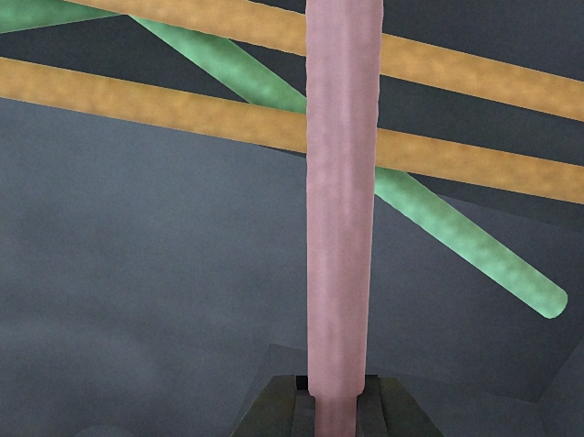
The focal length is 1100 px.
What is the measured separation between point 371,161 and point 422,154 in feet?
0.255

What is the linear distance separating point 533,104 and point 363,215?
0.081m

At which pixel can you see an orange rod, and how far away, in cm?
[80,87], 16.4 cm

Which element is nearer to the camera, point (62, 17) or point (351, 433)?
point (351, 433)

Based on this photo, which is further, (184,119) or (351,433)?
(184,119)

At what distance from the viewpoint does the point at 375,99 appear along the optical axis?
0.088 m

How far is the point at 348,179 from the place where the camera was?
0.092m

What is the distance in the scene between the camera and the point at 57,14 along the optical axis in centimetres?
16.6

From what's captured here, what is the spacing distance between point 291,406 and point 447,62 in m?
0.069

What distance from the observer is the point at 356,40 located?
0.272 ft

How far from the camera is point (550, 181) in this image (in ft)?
0.562

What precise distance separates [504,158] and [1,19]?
0.262 ft

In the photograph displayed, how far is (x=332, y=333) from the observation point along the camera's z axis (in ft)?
0.347

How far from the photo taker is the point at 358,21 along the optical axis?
8.2 centimetres

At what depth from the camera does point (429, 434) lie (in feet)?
0.349

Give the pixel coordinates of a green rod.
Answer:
(406,195)

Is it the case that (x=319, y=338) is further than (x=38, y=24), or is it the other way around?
(x=38, y=24)

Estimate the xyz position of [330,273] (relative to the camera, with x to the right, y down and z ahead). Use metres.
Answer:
(0.004, 0.005, 0.100)

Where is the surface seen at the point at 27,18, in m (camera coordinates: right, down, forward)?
(-0.040, -0.030, 0.167)
